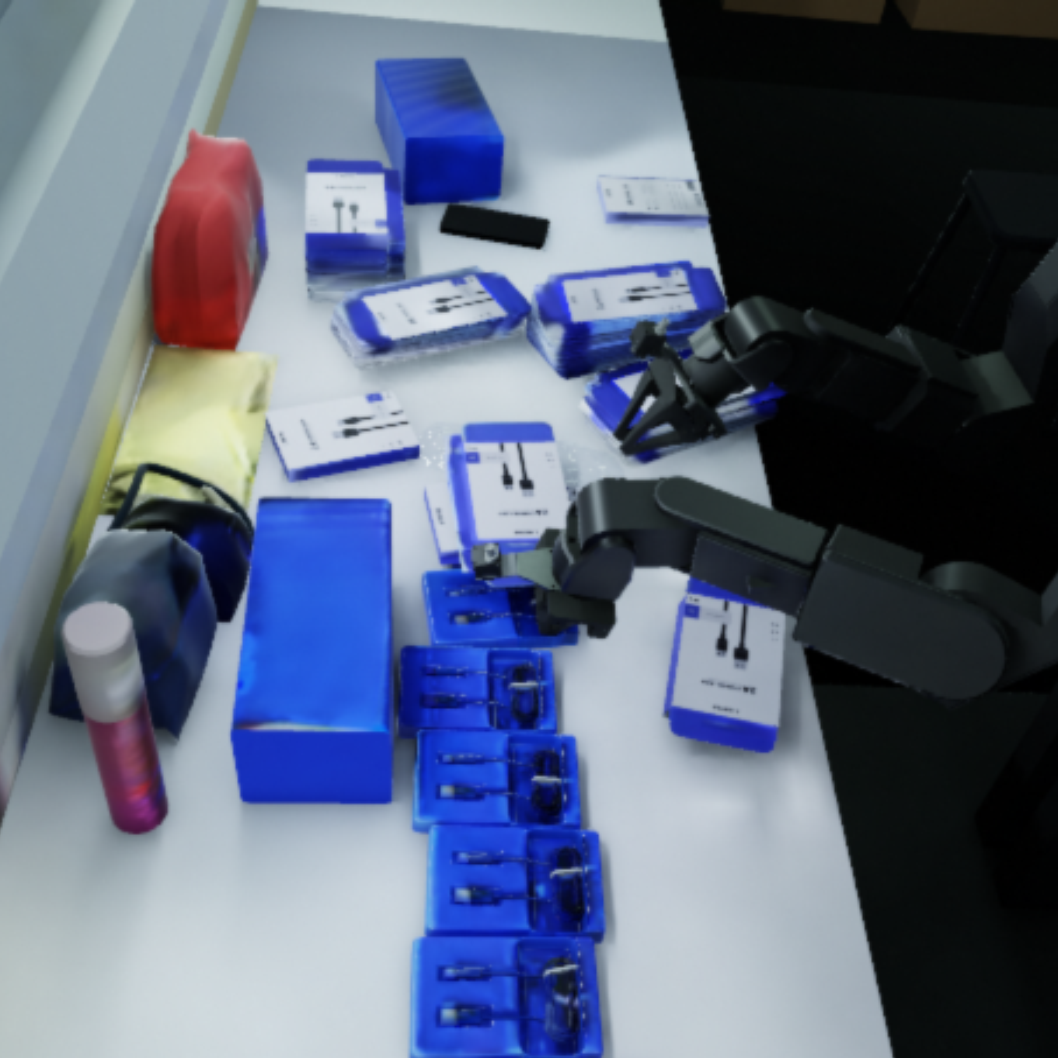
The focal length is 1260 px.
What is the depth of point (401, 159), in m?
1.770
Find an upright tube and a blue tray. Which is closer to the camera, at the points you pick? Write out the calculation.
Upright tube: at (133, 746), depth ≈ 98.2 cm
Blue tray: at (478, 635), depth ≈ 123.5 cm
Depths: 98.2 < 123.5
Closer to the camera: upright tube
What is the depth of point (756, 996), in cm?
102.1
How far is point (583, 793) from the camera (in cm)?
114.0
